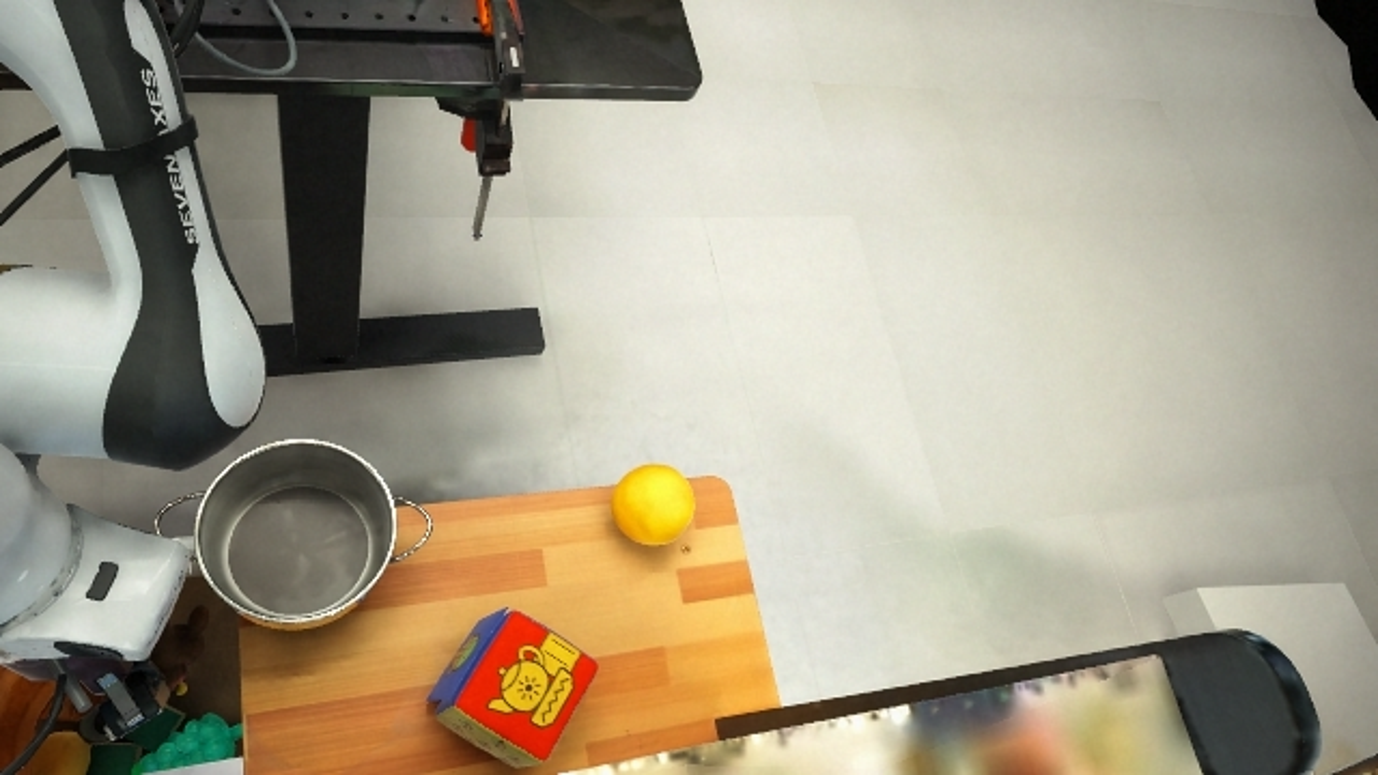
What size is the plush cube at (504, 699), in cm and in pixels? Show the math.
True size ≈ 9.6 cm
Opposite edges: (477, 746), (547, 629)
Apparent size = √((547 − 477)² + (746 − 629)²) = 136 px
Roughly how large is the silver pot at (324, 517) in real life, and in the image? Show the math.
True size ≈ 13.0 cm
Opposite edges: (220, 598), (361, 457)
Apparent size = √((361 − 220)² + (598 − 457)²) = 199 px
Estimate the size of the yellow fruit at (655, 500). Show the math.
True size ≈ 6.5 cm
Opposite edges: (624, 532), (682, 474)
Apparent size = √((682 − 624)² + (532 − 474)²) = 82 px
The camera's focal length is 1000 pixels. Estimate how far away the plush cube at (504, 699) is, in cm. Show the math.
Depth = focal length × true size ÷ apparent size = 1000 × 9.6 ÷ 136 = 70.6 cm
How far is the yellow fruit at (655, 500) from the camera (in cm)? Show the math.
Depth = focal length × true size ÷ apparent size = 1000 × 6.5 ÷ 82 = 79.3 cm
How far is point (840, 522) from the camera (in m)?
1.560
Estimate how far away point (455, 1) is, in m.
0.807
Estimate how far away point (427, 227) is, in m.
1.529
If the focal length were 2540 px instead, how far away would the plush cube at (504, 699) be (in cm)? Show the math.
Depth = focal length × true size ÷ apparent size = 2540 × 9.6 ÷ 136 = 179.3 cm
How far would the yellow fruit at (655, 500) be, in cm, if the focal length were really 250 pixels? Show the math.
Depth = focal length × true size ÷ apparent size = 250 × 6.5 ÷ 82 = 19.8 cm
